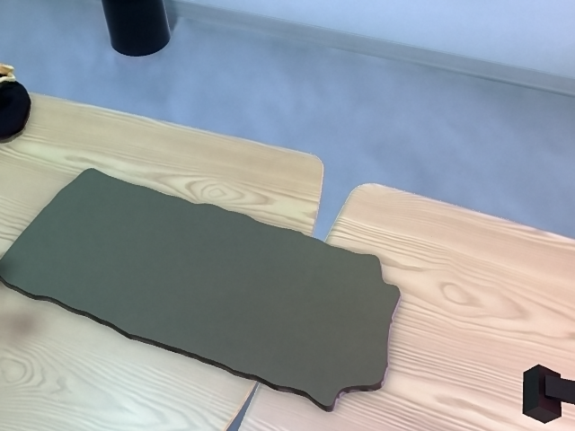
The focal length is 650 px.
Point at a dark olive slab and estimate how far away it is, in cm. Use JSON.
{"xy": [277, 320], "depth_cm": 87.1}
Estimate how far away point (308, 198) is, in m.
1.025
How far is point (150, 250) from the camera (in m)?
0.947
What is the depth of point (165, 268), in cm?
92.7
